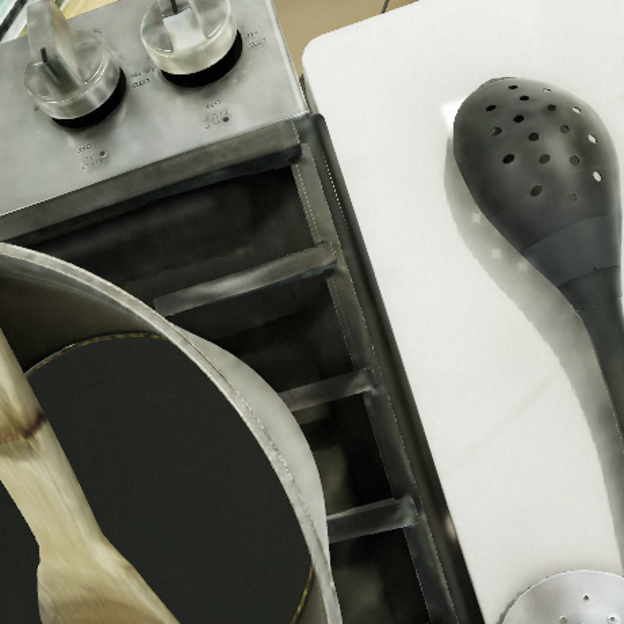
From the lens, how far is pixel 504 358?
0.251 metres

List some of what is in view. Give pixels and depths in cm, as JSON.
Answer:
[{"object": "black spoon", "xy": [552, 248], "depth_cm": 22.7}, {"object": "stove grate", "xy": [259, 149], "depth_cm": 23.9}, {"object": "range knob", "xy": [61, 50], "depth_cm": 25.3}]

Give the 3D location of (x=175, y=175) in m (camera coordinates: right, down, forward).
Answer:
(-0.066, -0.065, 0.241)

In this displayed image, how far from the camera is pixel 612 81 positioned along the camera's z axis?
0.264 meters

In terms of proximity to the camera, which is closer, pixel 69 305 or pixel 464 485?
pixel 69 305

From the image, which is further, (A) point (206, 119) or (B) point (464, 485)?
(A) point (206, 119)

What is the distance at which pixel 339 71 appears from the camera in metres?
0.276

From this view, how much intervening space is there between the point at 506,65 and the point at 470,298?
0.123 m

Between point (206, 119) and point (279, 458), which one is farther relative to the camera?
point (206, 119)

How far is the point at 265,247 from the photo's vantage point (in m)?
0.290

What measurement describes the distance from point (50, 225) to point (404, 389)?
0.192 meters

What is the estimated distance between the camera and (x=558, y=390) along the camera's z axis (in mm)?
248

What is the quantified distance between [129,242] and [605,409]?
262 mm

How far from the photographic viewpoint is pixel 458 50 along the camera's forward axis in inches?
10.73

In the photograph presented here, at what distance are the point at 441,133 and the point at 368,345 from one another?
0.393 feet

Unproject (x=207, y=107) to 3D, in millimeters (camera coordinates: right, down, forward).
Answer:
(-57, -111, 276)

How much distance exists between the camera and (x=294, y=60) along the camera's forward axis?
1264 millimetres

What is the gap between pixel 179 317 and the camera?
0.290 m
